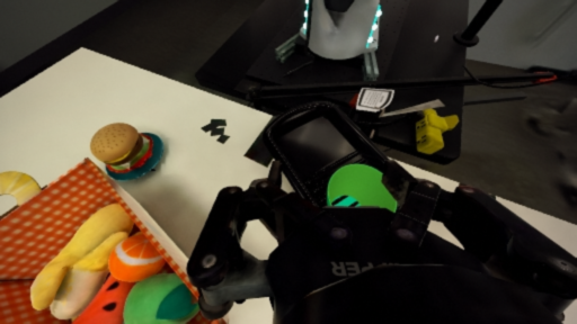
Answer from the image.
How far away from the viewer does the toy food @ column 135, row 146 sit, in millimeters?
311 millimetres
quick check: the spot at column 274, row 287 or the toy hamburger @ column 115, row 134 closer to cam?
the spot at column 274, row 287
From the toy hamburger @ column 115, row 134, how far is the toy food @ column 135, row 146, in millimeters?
30 millimetres
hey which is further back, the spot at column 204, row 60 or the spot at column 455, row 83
the spot at column 204, row 60
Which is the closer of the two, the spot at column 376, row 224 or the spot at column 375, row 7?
the spot at column 376, row 224
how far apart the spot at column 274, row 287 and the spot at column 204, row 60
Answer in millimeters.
2073 millimetres
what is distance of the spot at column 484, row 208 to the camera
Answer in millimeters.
94 millimetres
